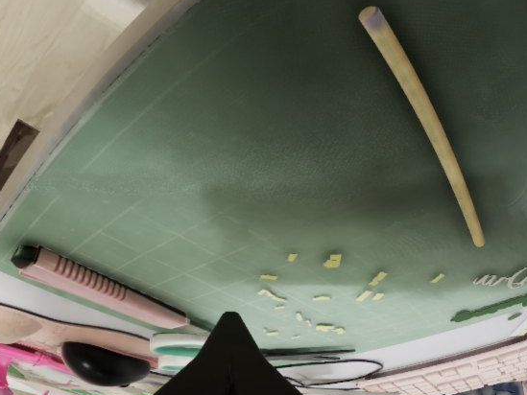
Depth aside, aligning with the black computer mouse at (93, 365) needs a move of 0.13m to the left and 0.17m down.
The left/right gap between the gripper fingers and the point at (345, 71) measures 0.03m to the right.
Relative to the end effector, the point at (462, 231) falls on the right.
Along its own axes, the gripper should go toward the point at (16, 231) by 0.10m to the left and 0.01m up.
Per the wrist feed, pointing the jaws at the point at (462, 231) needs a move up.
